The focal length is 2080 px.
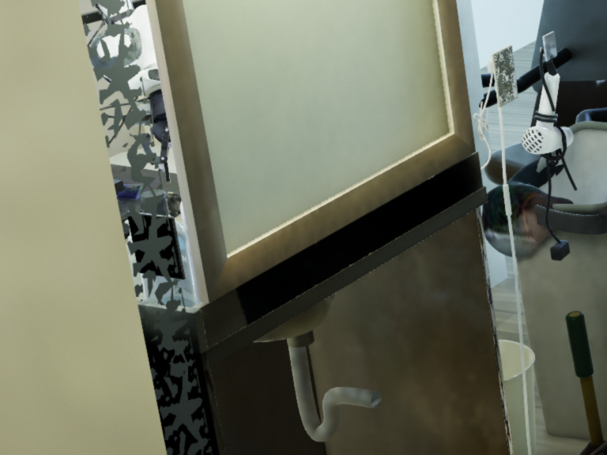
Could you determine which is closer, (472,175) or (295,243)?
(295,243)

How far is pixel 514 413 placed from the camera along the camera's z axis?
4.565 metres

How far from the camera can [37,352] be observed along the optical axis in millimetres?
3747

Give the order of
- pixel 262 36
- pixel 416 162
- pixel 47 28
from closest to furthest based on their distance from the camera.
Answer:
1. pixel 47 28
2. pixel 262 36
3. pixel 416 162

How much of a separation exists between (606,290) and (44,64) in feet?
5.968

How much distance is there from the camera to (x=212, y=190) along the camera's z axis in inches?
142.86

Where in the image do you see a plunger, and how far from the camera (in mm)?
[581,334], 4717 mm

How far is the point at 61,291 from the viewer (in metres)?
3.641

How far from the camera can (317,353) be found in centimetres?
470.4

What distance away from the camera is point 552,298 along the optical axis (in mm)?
4908

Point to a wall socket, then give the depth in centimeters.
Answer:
(507,94), 431.9 centimeters

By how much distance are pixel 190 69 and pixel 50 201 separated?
0.332 meters

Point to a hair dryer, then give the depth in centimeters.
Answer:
(554, 140), 446.8 centimeters

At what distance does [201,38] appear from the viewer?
11.741ft

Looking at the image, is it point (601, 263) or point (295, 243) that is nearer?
point (295, 243)

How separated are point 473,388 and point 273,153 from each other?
931mm

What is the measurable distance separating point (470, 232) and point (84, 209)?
104.8cm

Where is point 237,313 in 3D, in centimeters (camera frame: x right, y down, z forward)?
(-11.8, 15.4, 372.2)

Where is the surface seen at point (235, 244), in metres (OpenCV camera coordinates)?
(-0.120, 0.030, 3.700)

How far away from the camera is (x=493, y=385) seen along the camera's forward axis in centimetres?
439.7
